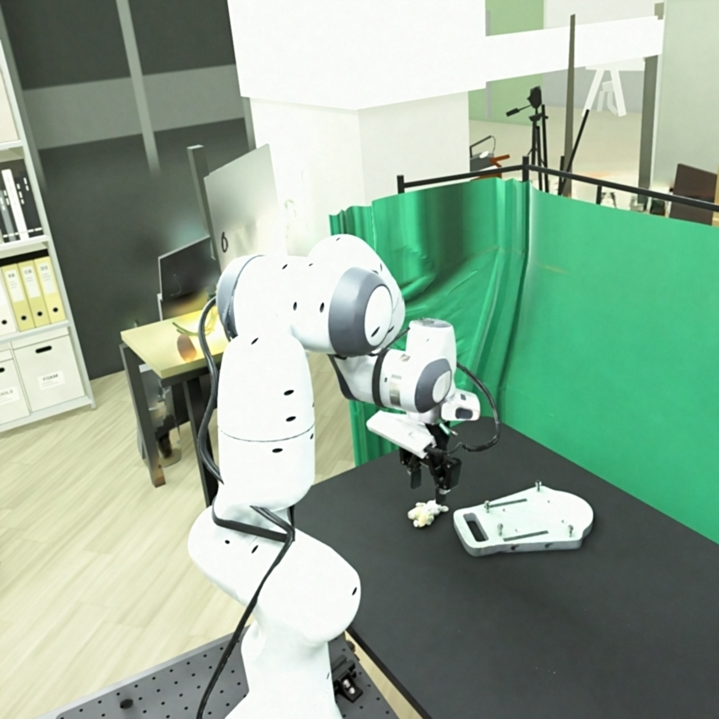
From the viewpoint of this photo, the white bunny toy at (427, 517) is 1.59 metres away.
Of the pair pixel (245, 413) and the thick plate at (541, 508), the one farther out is the thick plate at (541, 508).
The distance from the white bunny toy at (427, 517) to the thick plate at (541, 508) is 0.24 metres.
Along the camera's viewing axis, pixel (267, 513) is 0.85 metres out.
